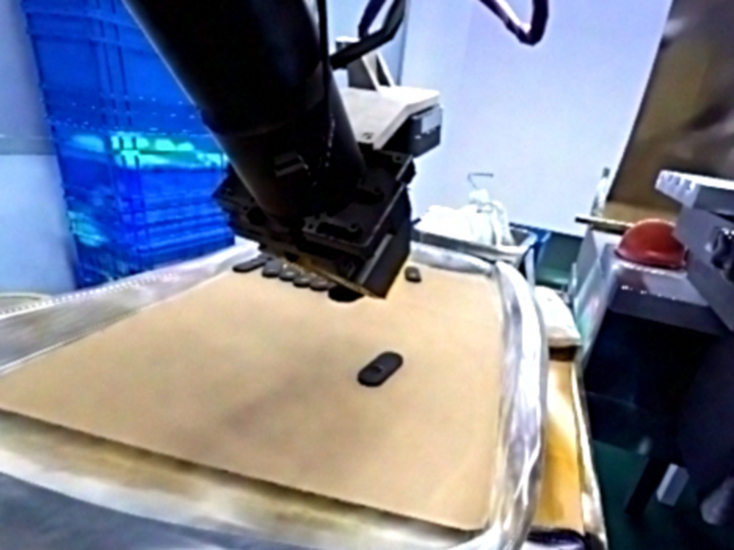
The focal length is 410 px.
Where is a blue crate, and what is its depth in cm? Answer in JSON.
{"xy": [143, 180], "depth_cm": 128.4}
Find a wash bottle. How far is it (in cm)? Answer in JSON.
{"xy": [480, 215], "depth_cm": 63.2}
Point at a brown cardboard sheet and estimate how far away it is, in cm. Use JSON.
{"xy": [212, 378], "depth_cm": 27.9}
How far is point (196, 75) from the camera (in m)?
0.138
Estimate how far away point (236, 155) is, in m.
0.167
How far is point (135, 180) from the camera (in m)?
1.261
